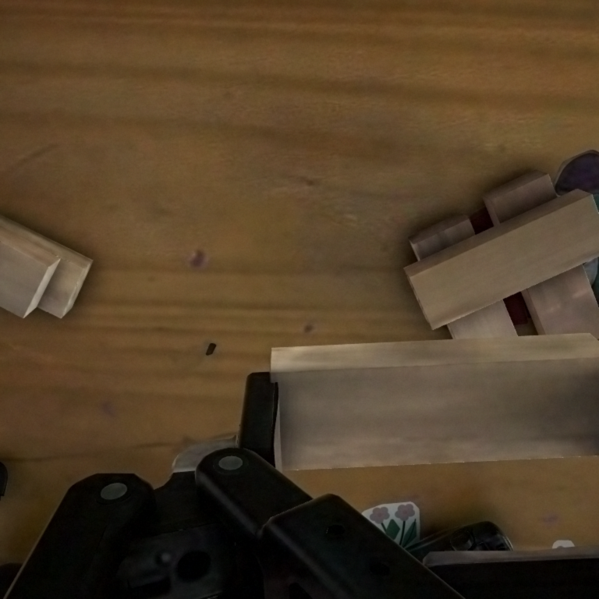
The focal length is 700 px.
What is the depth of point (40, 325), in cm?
30.7
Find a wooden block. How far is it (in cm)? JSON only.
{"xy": [446, 392], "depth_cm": 15.2}
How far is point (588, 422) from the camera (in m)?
0.155
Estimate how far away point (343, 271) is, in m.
0.301
